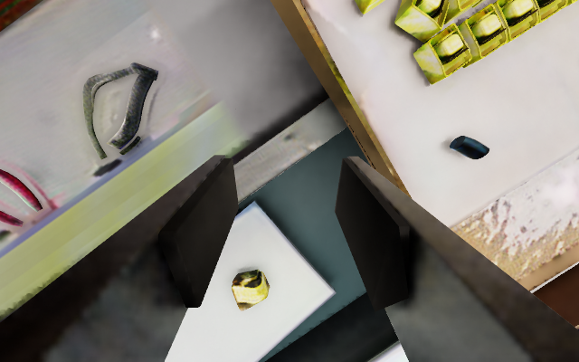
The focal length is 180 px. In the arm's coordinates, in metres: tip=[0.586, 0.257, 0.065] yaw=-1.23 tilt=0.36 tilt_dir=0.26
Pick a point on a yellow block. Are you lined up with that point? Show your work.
Yellow block: pixel (451, 50)
Where the gripper would land: (281, 170)
Offset right in the picture ~ 0.098 m
Offset up in the picture ~ 0.075 m
Picture right, in the arm's axes = (cos(yaw), sin(yaw)) = (cos(-1.23), sin(-1.23)) = (0.334, -0.942)
Picture up, in the arm's axes = (-sin(yaw), cos(yaw)) = (0.942, 0.334)
Move = offset right * picture right + offset up * picture up = 0.098 * (0.334, -0.942) + 0.075 * (0.942, 0.334) = (0.103, -0.067) m
New position = tip + move = (0.586, 0.257) + (0.103, -0.067) = (0.689, 0.190) m
Distance to move = sqrt(0.103**2 + (-0.067)**2) = 0.123 m
Lined up (within 0.02 m)? 0.123 >= 0.02, so no
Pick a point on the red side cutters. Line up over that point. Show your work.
Red side cutters: pixel (9, 178)
Where the gripper would land: (281, 170)
Offset right in the picture ~ -0.355 m
Offset up in the picture ~ -0.017 m
Picture right, in the arm's axes = (cos(yaw), sin(yaw)) = (cos(-1.23), sin(-1.23)) = (0.334, -0.942)
Picture up, in the arm's axes = (-sin(yaw), cos(yaw)) = (0.942, 0.334)
Move = offset right * picture right + offset up * picture up = -0.355 * (0.334, -0.942) + (-0.017) * (0.942, 0.334) = (-0.135, 0.329) m
New position = tip + move = (0.586, 0.257) + (-0.135, 0.329) = (0.451, 0.586) m
Distance to move = sqrt((-0.135)**2 + 0.329**2) = 0.356 m
Lined up to begin with (within 0.02 m)? 0.356 >= 0.02, so no
